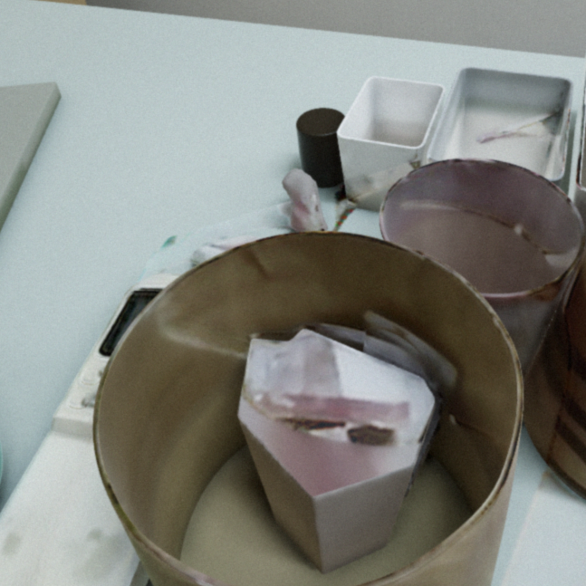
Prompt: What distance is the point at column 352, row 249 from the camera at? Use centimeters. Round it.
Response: about 21 centimetres

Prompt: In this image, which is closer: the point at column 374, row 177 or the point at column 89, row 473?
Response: the point at column 89, row 473

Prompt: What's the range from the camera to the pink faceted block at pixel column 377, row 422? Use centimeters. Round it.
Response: about 22 centimetres

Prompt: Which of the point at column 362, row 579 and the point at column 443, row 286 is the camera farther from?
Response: the point at column 362, row 579

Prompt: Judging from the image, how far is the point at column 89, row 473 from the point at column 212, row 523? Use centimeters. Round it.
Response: about 5 centimetres

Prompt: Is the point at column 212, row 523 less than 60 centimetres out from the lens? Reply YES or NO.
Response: YES

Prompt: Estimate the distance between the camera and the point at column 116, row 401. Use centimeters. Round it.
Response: about 19 centimetres

